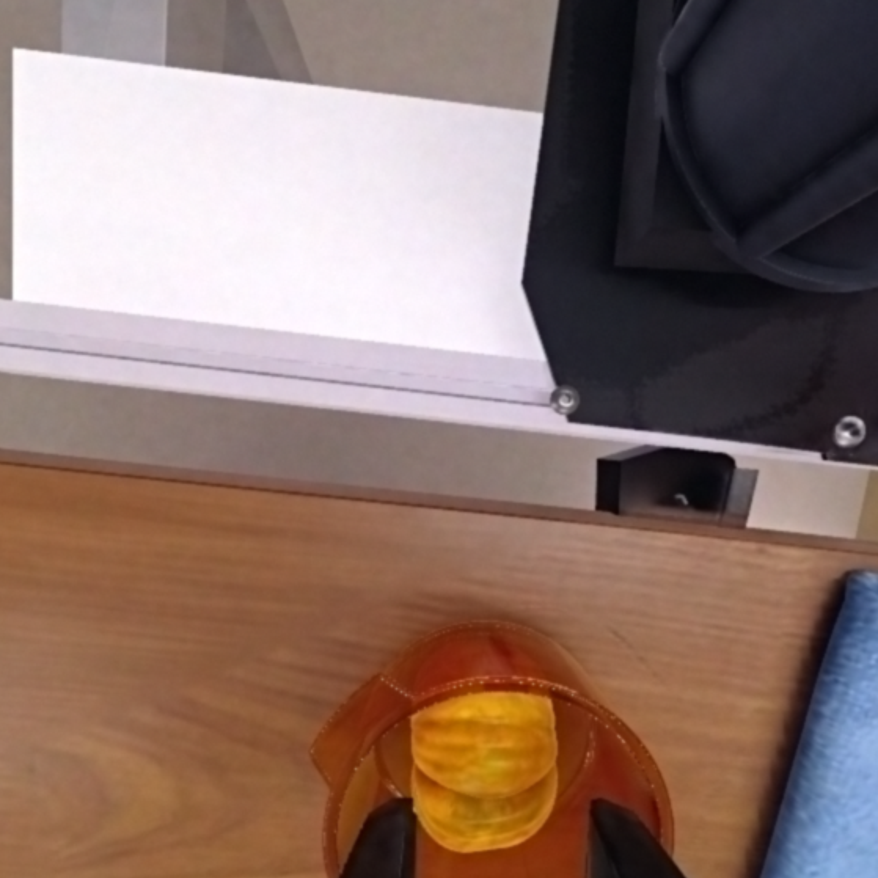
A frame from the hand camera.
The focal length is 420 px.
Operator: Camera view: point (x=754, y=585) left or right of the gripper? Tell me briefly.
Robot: Easy: right.
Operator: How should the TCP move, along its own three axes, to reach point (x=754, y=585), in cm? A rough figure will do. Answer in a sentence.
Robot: It's 9 centimeters right, 5 centimeters up and 4 centimeters forward in the gripper's frame.
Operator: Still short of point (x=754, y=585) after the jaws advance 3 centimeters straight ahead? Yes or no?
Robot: yes
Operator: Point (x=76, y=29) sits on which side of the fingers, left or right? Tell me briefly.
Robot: Confirmed: left.
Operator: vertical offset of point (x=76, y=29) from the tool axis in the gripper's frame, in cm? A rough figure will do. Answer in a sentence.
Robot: It's 25 centimeters up.
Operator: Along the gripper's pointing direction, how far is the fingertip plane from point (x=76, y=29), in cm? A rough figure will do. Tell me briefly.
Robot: Roughly 8 centimeters.
